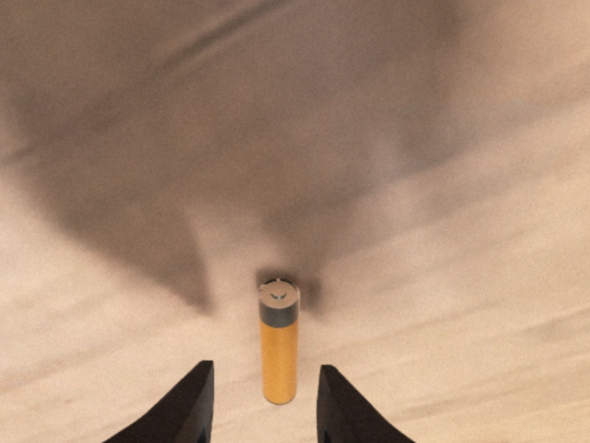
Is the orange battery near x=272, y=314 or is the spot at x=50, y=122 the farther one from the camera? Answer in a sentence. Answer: Depth comparison of the orange battery near x=272, y=314 and the spot at x=50, y=122: the farther is the orange battery near x=272, y=314.
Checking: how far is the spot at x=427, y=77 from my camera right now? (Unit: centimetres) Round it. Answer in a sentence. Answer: Looking through the camera, the spot at x=427, y=77 is about 9 centimetres away.
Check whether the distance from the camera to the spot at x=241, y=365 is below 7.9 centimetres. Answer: no
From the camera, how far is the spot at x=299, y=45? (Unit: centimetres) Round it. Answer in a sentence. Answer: In camera coordinates, the spot at x=299, y=45 has a depth of 8 centimetres.
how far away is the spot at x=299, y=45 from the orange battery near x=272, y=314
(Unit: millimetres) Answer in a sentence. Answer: Taking depth into account, the orange battery near x=272, y=314 and the spot at x=299, y=45 are 59 millimetres apart.
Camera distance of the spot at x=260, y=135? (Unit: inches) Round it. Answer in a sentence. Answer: In this image, the depth of the spot at x=260, y=135 is roughly 4 inches.
